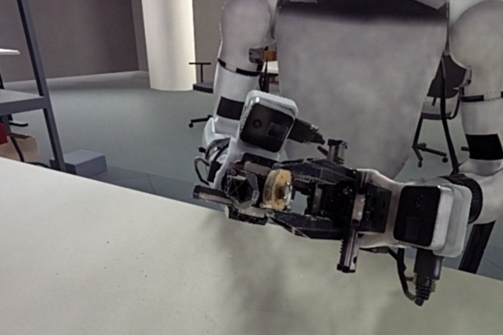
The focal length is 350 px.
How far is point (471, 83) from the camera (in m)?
0.411
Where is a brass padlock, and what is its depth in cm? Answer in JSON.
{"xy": [281, 196], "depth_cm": 20.8}
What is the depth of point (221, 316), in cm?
34.5
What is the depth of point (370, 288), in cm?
39.6
